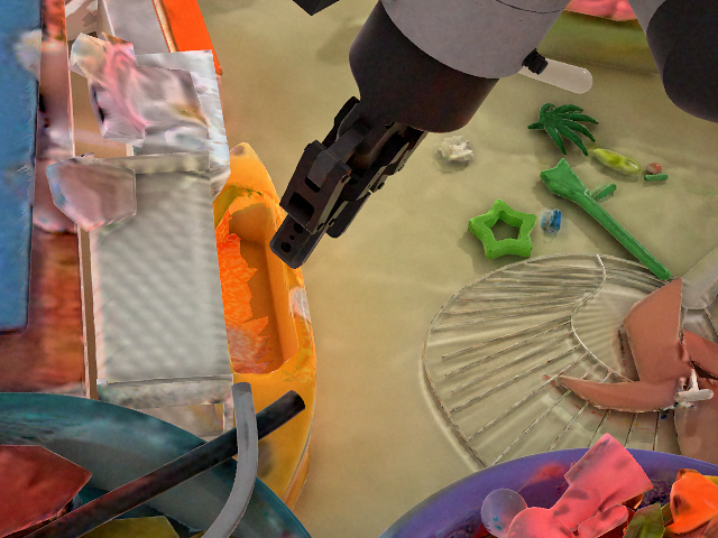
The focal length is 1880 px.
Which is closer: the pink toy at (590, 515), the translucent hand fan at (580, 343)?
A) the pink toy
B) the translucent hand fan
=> A)
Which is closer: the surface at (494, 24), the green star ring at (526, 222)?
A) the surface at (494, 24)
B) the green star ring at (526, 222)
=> A)
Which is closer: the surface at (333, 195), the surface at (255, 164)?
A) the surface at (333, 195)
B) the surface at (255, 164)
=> A)
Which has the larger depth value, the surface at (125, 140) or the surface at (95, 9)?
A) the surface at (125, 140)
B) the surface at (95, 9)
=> B)
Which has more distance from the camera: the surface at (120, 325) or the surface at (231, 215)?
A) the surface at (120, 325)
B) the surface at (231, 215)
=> B)
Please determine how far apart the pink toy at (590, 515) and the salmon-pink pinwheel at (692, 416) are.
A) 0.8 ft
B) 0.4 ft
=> A)
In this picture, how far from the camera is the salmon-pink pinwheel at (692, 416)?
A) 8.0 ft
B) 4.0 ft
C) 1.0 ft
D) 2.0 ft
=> B)
